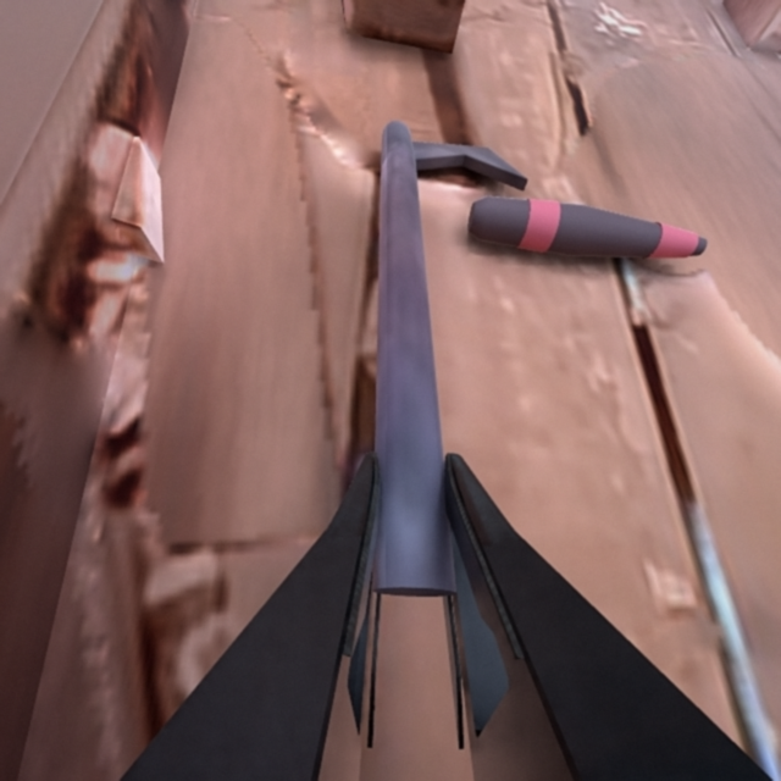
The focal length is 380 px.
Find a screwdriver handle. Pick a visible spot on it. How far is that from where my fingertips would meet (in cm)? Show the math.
Where the fingertips would meet: at (409, 471), depth: about 10.9 cm
Screwdriver handle: at (533, 215), depth: about 20.8 cm
Forward = object depth - fingertip depth = 20.8 - 10.9 = 9.9 cm
Right of the fingertips: about 7.4 cm
Down from the fingertips: about -12.0 cm
Straight-line distance = sqrt(forward^2 + right^2 + down^2) = sqrt(9.9^2 + 7.4^2 + (-12.0)^2) = 17.2 cm
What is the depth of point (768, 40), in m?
0.364
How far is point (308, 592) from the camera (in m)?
0.059
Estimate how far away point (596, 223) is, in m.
0.208
